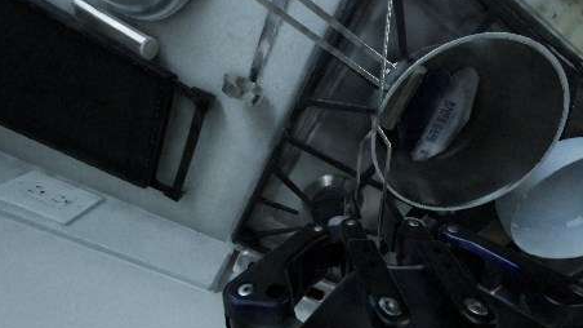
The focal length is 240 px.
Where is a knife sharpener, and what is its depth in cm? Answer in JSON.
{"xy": [437, 122], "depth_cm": 30.0}
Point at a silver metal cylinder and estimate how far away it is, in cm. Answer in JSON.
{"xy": [124, 36], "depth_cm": 30.8}
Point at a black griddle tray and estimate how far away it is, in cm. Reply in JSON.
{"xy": [121, 109], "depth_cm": 36.3}
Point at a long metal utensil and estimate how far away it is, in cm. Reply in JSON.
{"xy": [252, 98], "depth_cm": 31.8}
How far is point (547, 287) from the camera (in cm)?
8.4
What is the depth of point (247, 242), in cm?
47.1
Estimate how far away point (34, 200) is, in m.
0.410
